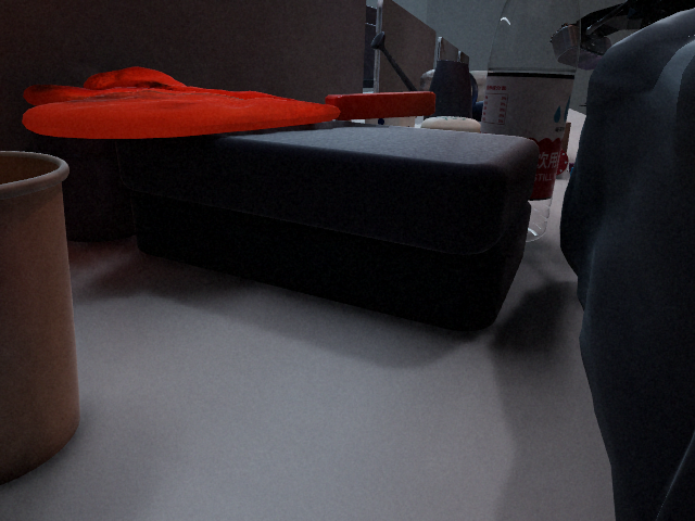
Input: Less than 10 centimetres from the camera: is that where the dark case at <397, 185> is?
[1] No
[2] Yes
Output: 1
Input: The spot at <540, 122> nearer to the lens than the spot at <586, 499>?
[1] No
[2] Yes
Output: 1
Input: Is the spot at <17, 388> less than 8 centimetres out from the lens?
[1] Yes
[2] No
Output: 2
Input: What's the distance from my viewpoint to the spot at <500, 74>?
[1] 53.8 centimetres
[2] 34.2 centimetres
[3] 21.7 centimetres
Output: 2
